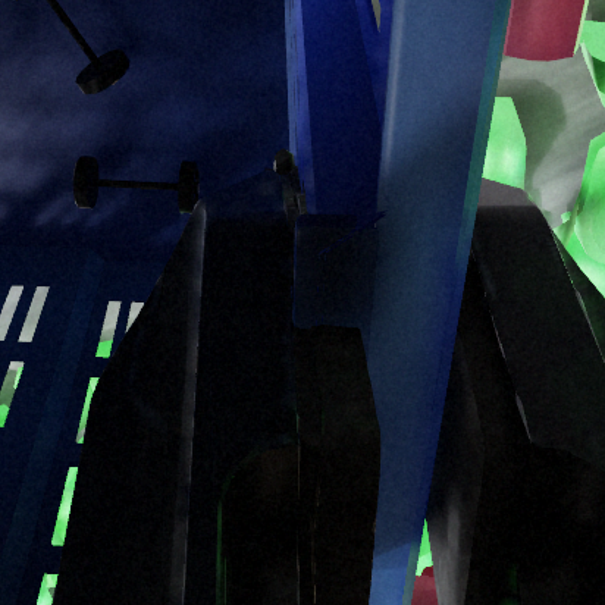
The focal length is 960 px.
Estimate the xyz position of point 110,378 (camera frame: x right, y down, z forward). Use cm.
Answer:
(-1.4, 0.5, 6.9)

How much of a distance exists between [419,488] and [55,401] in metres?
0.15

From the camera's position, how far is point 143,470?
0.06 metres

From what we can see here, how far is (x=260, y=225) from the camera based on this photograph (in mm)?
74

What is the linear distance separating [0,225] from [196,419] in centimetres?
20.1

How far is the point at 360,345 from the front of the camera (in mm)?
63

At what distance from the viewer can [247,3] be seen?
200 millimetres

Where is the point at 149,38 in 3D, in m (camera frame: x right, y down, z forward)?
(-0.034, -0.058, 0.207)

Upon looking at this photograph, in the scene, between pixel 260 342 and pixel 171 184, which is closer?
pixel 260 342

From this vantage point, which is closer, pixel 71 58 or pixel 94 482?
pixel 94 482

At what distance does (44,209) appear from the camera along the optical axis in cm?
23.9

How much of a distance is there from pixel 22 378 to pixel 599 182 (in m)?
0.15

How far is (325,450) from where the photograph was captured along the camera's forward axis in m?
0.06

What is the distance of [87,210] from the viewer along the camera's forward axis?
0.24 m

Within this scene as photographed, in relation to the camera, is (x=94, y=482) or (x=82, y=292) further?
(x=82, y=292)

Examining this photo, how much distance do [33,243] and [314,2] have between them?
17.4cm

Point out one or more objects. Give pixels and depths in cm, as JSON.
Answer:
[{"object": "black dumbbell-shaped rod", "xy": [82, 188], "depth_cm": 21.8}]

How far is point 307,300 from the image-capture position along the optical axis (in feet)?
0.21
